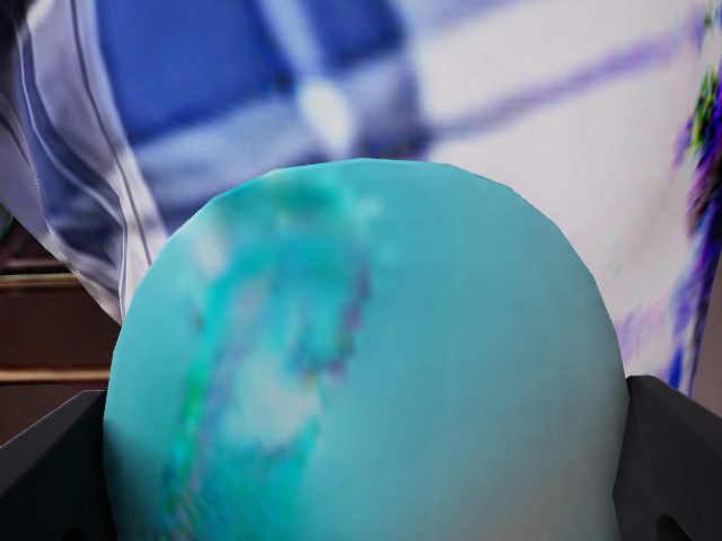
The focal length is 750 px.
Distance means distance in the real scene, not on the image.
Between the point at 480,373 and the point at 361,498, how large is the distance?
2.1cm

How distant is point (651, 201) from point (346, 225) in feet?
0.290

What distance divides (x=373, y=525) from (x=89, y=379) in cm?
37.2

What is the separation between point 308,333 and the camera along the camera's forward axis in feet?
0.240

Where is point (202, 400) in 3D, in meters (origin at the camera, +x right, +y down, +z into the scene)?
(-0.016, 0.013, 0.077)

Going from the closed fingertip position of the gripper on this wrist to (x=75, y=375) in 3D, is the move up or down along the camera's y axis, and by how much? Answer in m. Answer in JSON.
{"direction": "down", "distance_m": 0.042}

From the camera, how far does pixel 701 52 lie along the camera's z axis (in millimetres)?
132

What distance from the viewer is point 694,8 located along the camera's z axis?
129 mm

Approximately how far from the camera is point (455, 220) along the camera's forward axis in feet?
0.225

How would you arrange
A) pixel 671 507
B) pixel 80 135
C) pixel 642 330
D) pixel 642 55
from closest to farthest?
pixel 671 507
pixel 642 55
pixel 642 330
pixel 80 135

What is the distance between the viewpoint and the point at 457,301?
72 mm

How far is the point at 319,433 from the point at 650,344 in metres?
0.095

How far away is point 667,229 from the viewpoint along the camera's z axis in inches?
5.72

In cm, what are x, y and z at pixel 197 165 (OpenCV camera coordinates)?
(-3.1, -2.0, 14.3)

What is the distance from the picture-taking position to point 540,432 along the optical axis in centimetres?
8.1

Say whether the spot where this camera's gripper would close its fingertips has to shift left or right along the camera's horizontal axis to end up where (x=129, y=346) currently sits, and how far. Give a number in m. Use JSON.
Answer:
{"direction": "left", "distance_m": 0.024}

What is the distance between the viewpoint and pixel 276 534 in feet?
0.283

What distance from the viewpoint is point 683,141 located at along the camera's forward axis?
136 millimetres

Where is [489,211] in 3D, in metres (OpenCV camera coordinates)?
(0.012, -0.005, 0.069)

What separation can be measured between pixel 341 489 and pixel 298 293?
1.01 inches

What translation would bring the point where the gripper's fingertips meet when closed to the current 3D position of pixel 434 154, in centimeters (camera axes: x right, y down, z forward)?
(1.2, -3.8, 4.0)

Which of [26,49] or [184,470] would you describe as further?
[26,49]

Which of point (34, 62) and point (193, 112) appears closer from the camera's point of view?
point (193, 112)

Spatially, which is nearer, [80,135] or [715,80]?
[715,80]

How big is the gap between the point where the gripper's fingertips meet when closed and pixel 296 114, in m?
0.063

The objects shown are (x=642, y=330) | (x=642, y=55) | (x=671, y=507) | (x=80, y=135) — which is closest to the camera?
(x=671, y=507)
